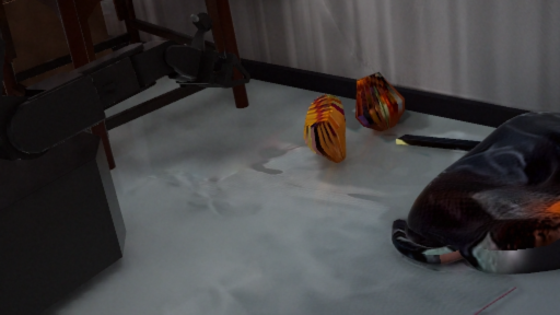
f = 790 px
(1) Camera distance of the small paper lotus at 385,115, in m? Reply in plain English.
Solution: In this image, the depth of the small paper lotus at 385,115 is roughly 1.77 meters.
(2) Camera distance of pixel 490,248, in m? Reply in plain English.
Solution: In this image, the depth of pixel 490,248 is roughly 1.32 meters.
(3) Camera distance of pixel 128,114, in m? Reply in plain English.
Solution: In this image, the depth of pixel 128,114 is roughly 1.84 meters.
(4) Camera distance of the black backpack at 520,209, in m? Reply in plain English.
Solution: In this image, the depth of the black backpack at 520,209 is roughly 1.36 meters.
(5) Camera distance of the pleated paper ornament at 330,114, in m? Reply in plain English.
Solution: In this image, the depth of the pleated paper ornament at 330,114 is roughly 1.65 meters.
